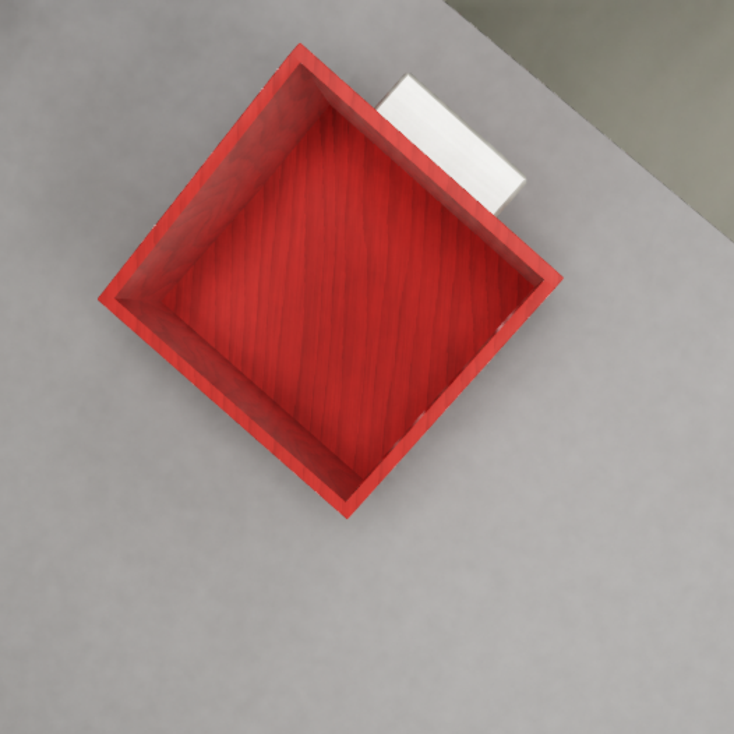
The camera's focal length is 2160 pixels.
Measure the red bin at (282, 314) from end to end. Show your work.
Physical size ≈ 8.2 cm
Edges: (216, 404), (466, 121)
Size in pixels = sqrt((466 - 216)^2 + (404 - 121)^2) = 378 px
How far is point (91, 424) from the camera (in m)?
0.538
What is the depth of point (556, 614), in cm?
54.3
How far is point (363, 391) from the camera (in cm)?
53.6
